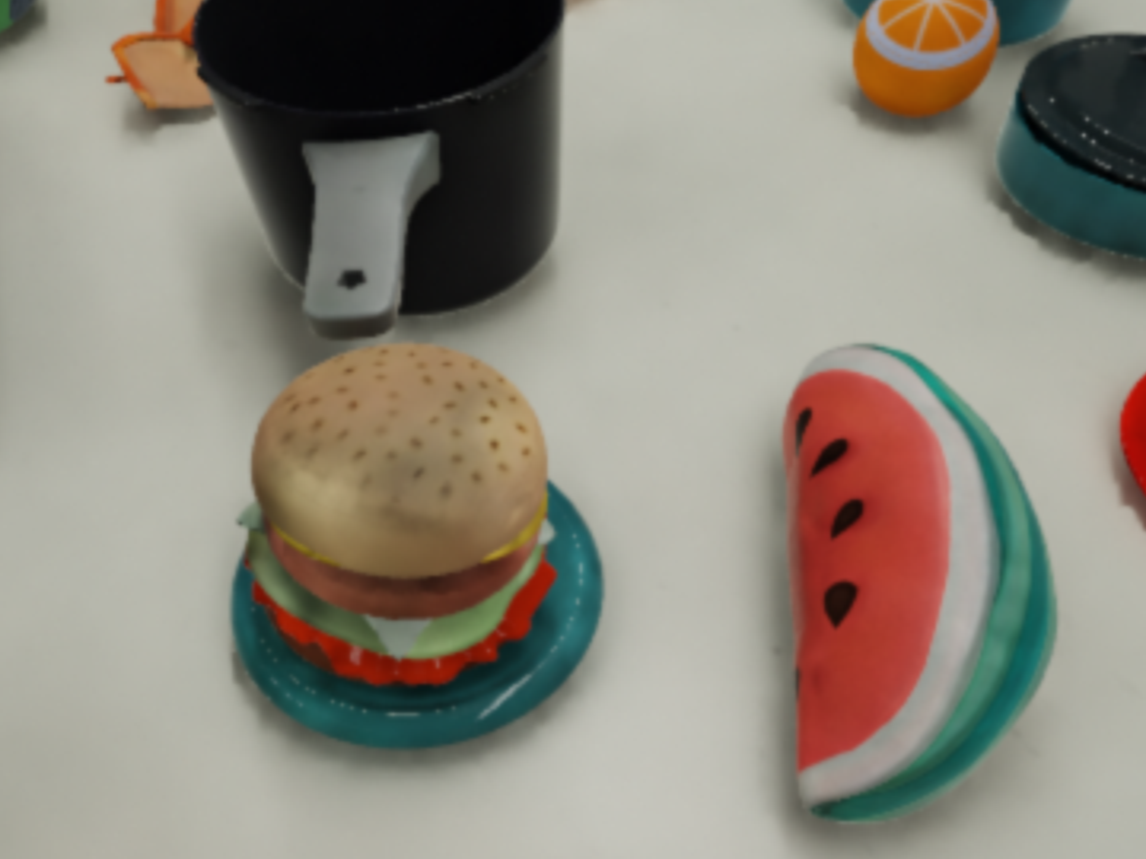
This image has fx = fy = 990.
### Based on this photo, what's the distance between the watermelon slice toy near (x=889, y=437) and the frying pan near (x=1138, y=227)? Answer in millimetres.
about 180 millimeters

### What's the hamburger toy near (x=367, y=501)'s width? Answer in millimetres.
about 73 millimeters

